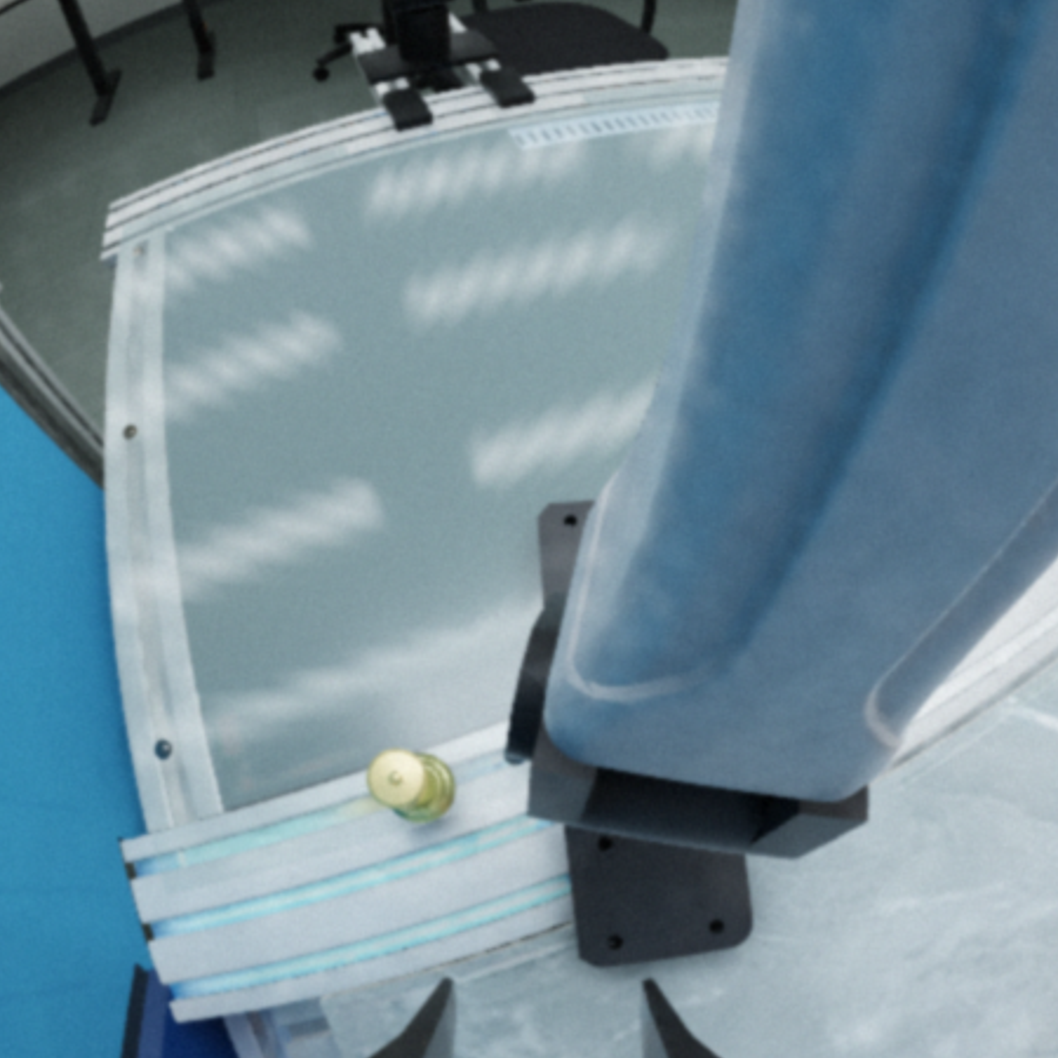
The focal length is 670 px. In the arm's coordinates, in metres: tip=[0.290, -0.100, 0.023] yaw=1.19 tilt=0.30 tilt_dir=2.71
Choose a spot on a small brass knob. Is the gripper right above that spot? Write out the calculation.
Small brass knob: pixel (393, 774)
Spot straight below the gripper: (547, 937)
Offset right in the image ≈ -0.053 m
Offset up in the image ≈ 0.063 m
Image right, in the arm's axes = (cos(yaw), sin(yaw)) = (cos(1.19), sin(1.19)) = (0.372, 0.928)
Image up, in the arm's axes = (-sin(yaw), cos(yaw)) = (-0.928, 0.372)
Move = offset right × image right + offset up × image up = -0.053 × (0.372, 0.928) + 0.063 × (-0.928, 0.372) = (-0.078, -0.026) m
Goal = tip + move = (0.290, -0.100) + (-0.078, -0.026) = (0.212, -0.126) m
Distance to move = √((-0.078)² + (-0.026)²) = 0.082 m
Lined up (within 0.02 m)? 0.082 ≥ 0.02, so no
